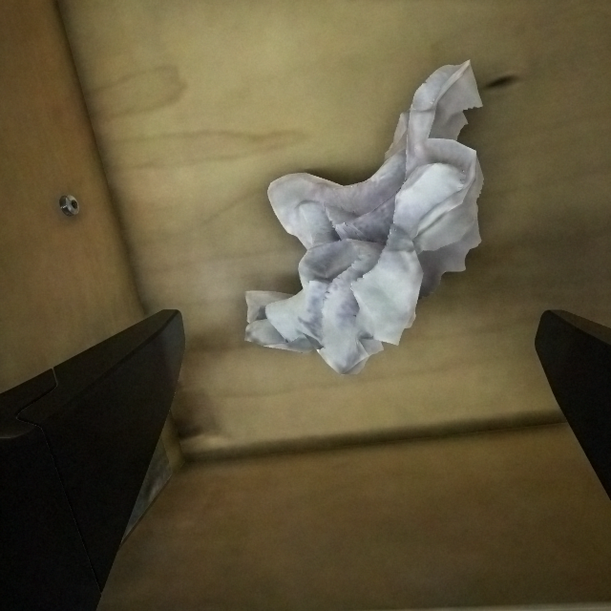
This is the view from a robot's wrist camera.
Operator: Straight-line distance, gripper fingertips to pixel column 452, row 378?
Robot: 3 inches
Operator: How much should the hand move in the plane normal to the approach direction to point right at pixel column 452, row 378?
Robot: 2 inches to the right; 2 inches down
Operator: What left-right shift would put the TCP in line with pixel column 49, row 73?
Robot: 4 inches to the left
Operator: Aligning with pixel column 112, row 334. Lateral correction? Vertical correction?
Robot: 3 inches to the left / 1 inch down
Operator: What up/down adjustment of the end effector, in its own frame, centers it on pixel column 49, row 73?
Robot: 2 inches up
